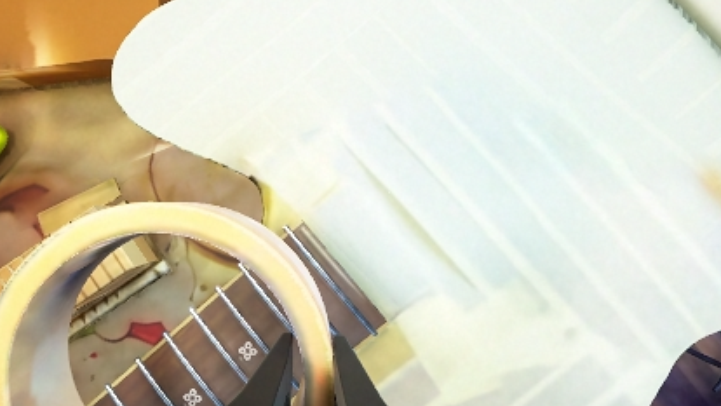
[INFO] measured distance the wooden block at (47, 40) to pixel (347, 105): 218 mm
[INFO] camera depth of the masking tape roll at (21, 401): 85 mm
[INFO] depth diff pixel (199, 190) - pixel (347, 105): 90 mm
